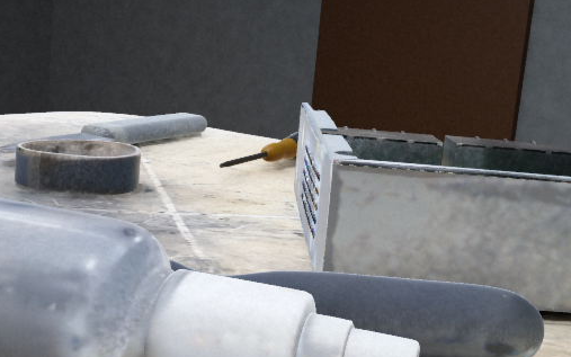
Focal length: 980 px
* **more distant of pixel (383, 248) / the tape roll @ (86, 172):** The tape roll @ (86, 172).
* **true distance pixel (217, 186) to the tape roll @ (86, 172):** 8 cm.
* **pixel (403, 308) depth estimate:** 25 cm.
